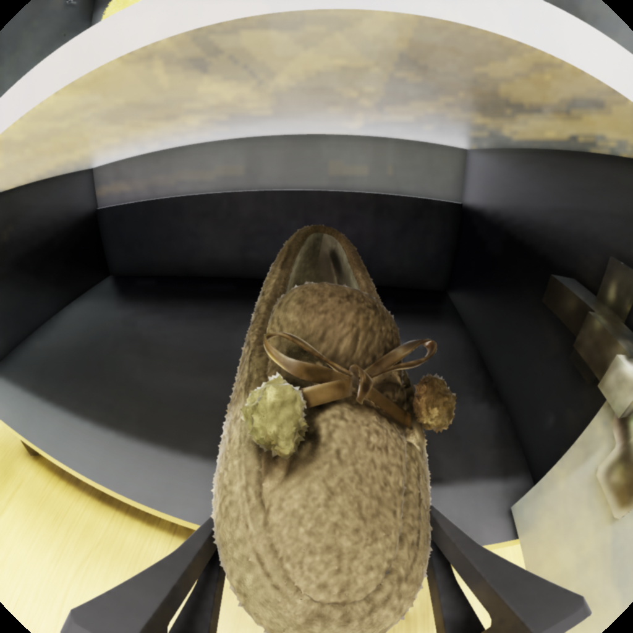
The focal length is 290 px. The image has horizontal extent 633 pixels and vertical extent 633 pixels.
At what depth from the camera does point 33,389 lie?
0.589 feet

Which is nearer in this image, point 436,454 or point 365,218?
point 436,454

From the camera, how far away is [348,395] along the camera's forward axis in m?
0.099

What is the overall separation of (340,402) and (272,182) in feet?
0.979

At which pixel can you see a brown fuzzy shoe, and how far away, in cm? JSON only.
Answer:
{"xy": [319, 560], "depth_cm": 6.0}

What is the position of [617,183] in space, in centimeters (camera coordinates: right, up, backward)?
(14.3, 6.3, -7.6)

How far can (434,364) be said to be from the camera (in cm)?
23.2

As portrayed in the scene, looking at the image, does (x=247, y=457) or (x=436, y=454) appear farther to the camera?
(x=436, y=454)

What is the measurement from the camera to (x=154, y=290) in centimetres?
35.5

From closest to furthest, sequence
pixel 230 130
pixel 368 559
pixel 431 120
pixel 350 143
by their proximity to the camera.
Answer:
pixel 368 559 < pixel 431 120 < pixel 230 130 < pixel 350 143

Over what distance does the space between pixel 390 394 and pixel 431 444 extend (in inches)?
3.36

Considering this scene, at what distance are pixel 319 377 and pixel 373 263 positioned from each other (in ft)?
0.913

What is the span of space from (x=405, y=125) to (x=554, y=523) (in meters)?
0.258

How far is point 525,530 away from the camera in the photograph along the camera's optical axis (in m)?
0.094

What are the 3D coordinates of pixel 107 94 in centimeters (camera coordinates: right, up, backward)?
(-6.9, 7.3, -6.0)

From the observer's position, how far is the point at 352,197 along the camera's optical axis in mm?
314

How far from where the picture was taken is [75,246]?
32.3cm

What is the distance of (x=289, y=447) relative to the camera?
6.7 centimetres
